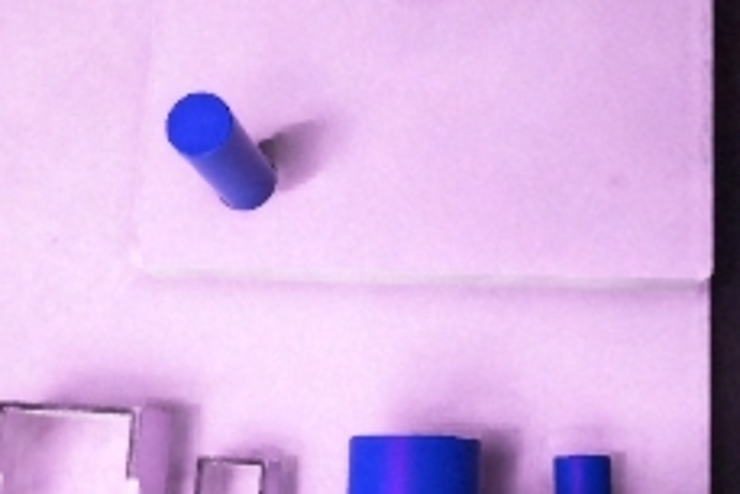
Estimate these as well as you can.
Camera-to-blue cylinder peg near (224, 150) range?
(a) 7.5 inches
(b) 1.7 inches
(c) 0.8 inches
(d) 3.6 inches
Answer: a
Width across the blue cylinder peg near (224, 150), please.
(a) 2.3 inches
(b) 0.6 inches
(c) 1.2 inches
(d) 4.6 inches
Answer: b
